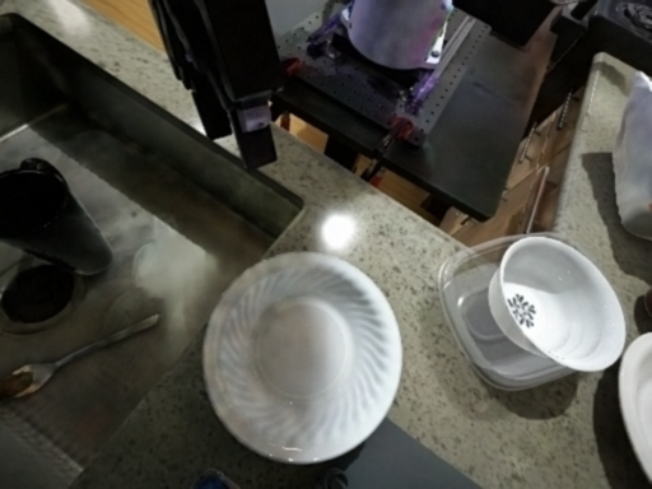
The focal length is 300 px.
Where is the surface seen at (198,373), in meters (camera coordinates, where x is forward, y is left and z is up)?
(0.280, 0.122, -0.123)

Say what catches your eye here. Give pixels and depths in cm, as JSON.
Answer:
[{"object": "spoon", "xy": [22, 380], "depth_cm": 36.7}, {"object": "white dish", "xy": [301, 403], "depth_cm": 28.2}, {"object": "black mug", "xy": [54, 223], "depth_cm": 31.3}]

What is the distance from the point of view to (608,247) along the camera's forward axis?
1.504ft

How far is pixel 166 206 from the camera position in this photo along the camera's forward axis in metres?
0.512

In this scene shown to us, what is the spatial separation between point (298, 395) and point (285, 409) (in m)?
0.017

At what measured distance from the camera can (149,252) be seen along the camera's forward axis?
0.474 meters

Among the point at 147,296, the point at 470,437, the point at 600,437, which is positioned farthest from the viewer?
the point at 147,296

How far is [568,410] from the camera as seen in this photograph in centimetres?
33.5

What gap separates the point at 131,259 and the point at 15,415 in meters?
0.225

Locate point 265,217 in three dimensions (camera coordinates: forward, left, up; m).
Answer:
(0.484, 0.099, 0.045)

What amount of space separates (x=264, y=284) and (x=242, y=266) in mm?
210

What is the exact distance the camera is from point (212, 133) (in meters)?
0.249

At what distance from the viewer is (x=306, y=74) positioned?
19.02 inches

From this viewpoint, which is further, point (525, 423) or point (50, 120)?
point (50, 120)

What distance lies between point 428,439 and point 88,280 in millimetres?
500

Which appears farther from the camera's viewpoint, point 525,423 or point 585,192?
point 585,192

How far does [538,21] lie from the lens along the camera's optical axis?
63.3 cm

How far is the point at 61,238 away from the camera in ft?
1.095
